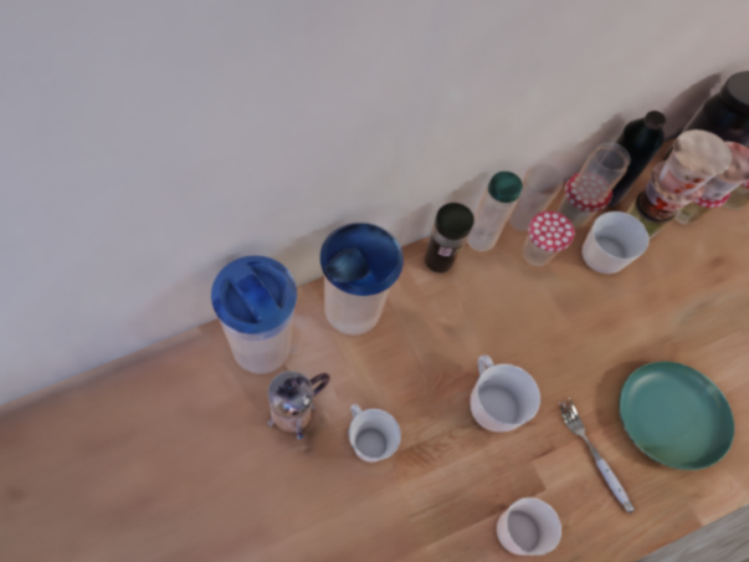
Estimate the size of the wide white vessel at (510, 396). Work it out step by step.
True size ≈ 10.9 cm
Edges: (473, 389), (540, 403)
Size in the image = √((540 - 473)² + (403 - 389)²) = 68 px
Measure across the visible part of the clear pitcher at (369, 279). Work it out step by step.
True size ≈ 11.9 cm
Edges: (324, 279), (397, 279)
Size in the image = 397 - 324 = 73 px
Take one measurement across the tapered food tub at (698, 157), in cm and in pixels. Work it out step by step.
True size ≈ 8.9 cm
Edges: (676, 138), (706, 182)
Size in the image = √((706 - 676)² + (182 - 138)²) = 53 px
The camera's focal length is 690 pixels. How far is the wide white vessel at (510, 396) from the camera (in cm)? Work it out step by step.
Distance from the camera = focal length · true size / size in the image = 690 · 10.9 / 68 = 110.6 cm
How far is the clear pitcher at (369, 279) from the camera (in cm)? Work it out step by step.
Distance from the camera = focal length · true size / size in the image = 690 · 11.9 / 73 = 112.5 cm
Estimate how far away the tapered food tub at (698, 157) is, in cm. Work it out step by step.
Distance from the camera = focal length · true size / size in the image = 690 · 8.9 / 53 = 115.9 cm
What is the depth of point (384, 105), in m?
0.920
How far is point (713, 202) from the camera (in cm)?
126.8
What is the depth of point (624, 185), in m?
1.304
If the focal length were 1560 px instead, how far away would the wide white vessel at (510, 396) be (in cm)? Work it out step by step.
Distance from the camera = focal length · true size / size in the image = 1560 · 10.9 / 68 = 250.1 cm
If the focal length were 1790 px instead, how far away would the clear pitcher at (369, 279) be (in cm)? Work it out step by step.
Distance from the camera = focal length · true size / size in the image = 1790 · 11.9 / 73 = 291.8 cm
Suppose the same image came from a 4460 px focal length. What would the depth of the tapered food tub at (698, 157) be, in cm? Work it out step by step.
Distance from the camera = focal length · true size / size in the image = 4460 · 8.9 / 53 = 748.9 cm
